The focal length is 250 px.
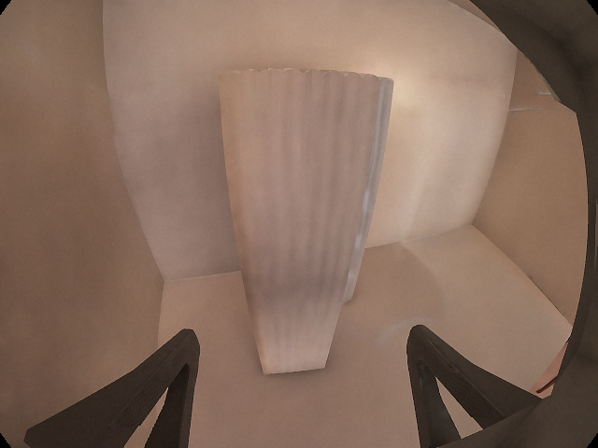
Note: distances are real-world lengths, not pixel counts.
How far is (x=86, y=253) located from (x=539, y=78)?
0.525 metres

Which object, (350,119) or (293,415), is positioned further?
(293,415)

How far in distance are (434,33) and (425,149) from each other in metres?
0.140

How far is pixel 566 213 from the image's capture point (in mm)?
201

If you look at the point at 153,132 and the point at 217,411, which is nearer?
the point at 217,411

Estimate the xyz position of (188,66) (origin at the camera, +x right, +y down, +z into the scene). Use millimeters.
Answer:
(-88, -125, 158)

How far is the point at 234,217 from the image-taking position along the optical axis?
9.7 centimetres

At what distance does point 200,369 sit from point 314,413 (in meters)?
0.106

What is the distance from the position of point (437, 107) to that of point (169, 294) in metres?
0.376

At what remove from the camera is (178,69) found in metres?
0.157

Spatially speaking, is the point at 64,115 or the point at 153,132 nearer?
the point at 64,115

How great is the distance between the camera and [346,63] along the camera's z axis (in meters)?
0.190

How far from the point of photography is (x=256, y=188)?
0.091 meters

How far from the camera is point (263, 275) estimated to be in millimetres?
117

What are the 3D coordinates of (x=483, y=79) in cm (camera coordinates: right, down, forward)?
(24.1, -18.9, 22.7)

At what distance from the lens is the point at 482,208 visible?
1.177ft

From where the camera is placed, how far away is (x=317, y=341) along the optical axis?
0.162 metres

